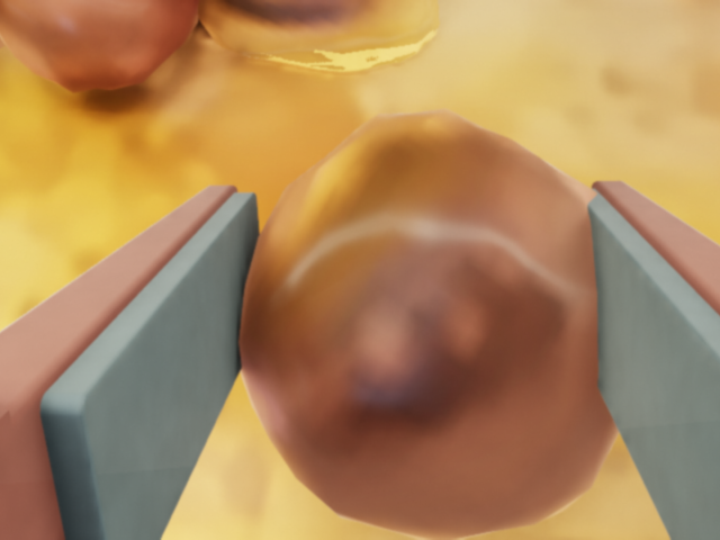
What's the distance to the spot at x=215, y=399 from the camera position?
0.083 metres.
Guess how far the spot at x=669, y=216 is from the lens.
0.084 metres.
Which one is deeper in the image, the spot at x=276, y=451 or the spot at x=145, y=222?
The spot at x=145, y=222.
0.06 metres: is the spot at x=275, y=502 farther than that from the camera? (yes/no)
Yes.
